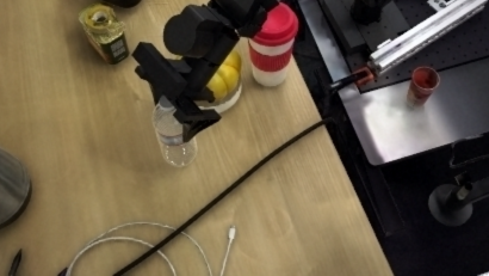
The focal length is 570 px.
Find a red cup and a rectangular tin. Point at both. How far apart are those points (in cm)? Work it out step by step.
Red cup: at (421, 81), depth ≈ 113.9 cm
Rectangular tin: at (103, 41), depth ≈ 109.6 cm
Offset across the image ≈ 62.9 cm
Depth offset = 113.9 - 109.6 = 4.3 cm
Straight-line distance = sqrt(offset across the image^2 + depth offset^2) = sqrt(62.9^2 + 4.3^2) = 63.0 cm
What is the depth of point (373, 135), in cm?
112.9
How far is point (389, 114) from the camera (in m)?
1.153
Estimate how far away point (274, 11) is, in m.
1.014
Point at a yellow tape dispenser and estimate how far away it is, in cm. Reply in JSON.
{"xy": [113, 31], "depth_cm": 108.6}
